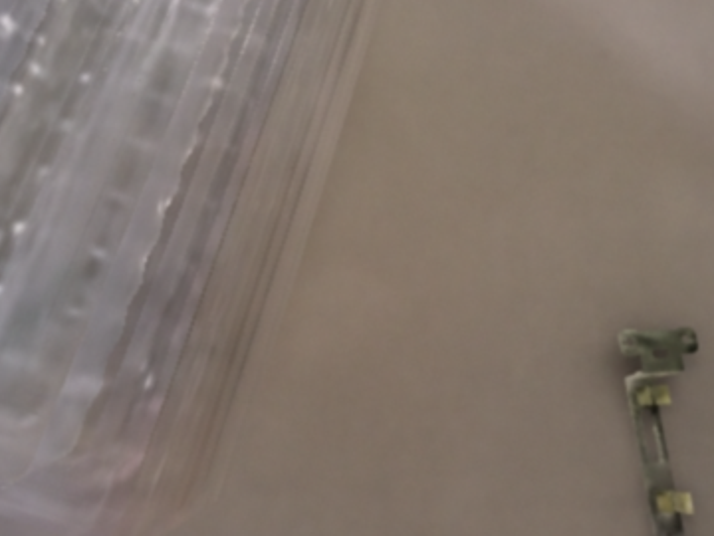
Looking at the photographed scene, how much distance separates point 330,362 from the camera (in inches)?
11.07

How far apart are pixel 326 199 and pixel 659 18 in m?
0.20

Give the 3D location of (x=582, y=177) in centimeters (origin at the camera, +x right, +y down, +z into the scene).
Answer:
(10.6, -4.3, 30.8)

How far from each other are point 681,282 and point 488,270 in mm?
86

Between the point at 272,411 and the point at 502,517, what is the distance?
0.332 feet

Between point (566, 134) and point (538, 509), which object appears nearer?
point (538, 509)

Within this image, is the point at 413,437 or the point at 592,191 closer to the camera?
the point at 413,437

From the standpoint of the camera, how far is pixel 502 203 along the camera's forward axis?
0.994 ft

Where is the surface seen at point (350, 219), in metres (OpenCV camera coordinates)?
(-0.004, -0.023, 0.297)

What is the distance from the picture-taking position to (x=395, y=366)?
282 mm

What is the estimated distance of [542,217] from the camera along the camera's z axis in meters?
0.30

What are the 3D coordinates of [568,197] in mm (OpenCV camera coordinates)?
(98, -34, 305)

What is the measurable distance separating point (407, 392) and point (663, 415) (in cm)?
10.7

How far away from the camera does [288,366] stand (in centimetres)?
28.0

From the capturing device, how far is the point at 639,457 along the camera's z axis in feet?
0.92

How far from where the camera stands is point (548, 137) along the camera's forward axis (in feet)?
1.02

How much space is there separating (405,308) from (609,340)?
8.9cm

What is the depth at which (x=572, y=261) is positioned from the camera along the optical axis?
0.30 m

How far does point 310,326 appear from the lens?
284 mm

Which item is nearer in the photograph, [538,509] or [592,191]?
[538,509]

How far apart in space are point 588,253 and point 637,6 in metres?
0.14
